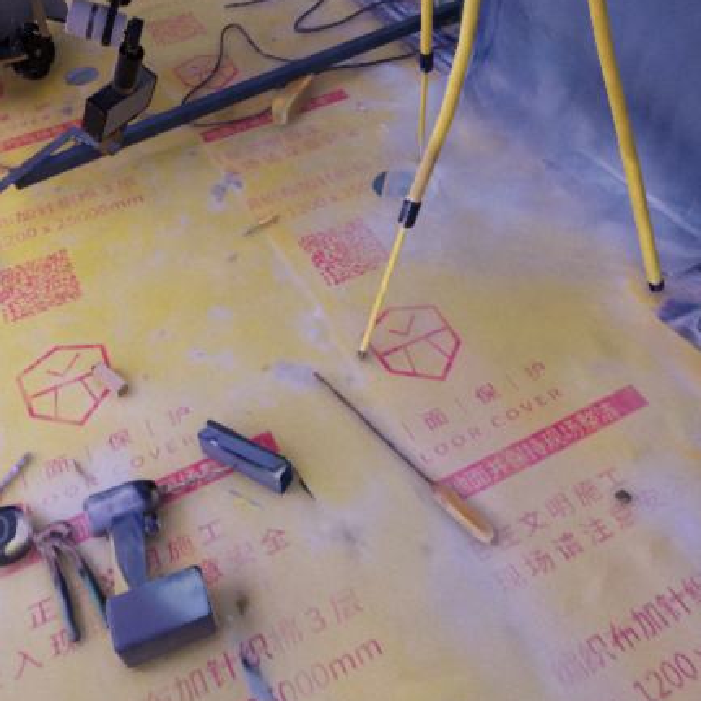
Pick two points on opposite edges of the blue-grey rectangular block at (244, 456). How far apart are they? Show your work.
Real size ≈ 15.3 cm
Endpoints: (198, 432), (290, 480)
Apparent size = √((290 − 198)² + (480 − 432)²) = 104 px
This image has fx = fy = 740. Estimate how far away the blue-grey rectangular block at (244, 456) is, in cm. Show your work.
Depth = focal length × real size / apparent size = 740 × 15.3 / 104 = 108.9 cm
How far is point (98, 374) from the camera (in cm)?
120.4
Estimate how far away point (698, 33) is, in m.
1.176
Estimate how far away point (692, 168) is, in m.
1.260
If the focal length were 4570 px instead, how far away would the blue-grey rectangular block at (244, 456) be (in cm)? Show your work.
Depth = focal length × real size / apparent size = 4570 × 15.3 / 104 = 672.3 cm
